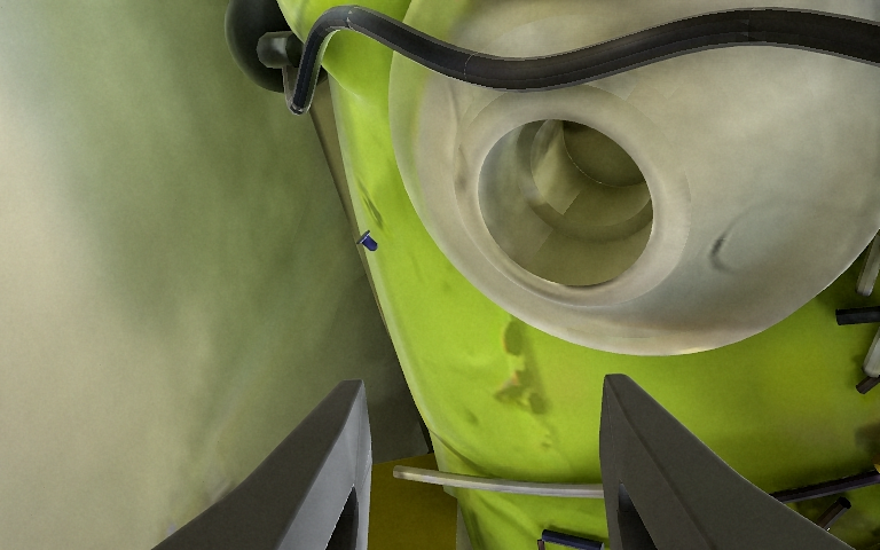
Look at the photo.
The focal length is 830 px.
Side offset from my fingertips to the long black rod located at column 842, row 484?
Answer:
0.094 meters right, more or less.
After a 0.03 meters push forward along its pointing axis, is the end effector still shy of the short black offcut located at column 842, row 503?
Answer:
yep
Which way is the short dark cylinder located at column 568, row 539 from the fingertips, left or right, and how far?
Answer:
Something like 0.033 meters right.
What's the left-right separation from the fingertips to the black cord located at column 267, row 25?
Answer:
I'd say 0.067 meters left.
How far to the side of the end effector does the short black offcut located at column 842, row 503 lie?
Answer:
Approximately 0.096 meters right.
Is pixel column 72, row 1 found on the right side of the jaws from the camera's view?
Answer:
nope
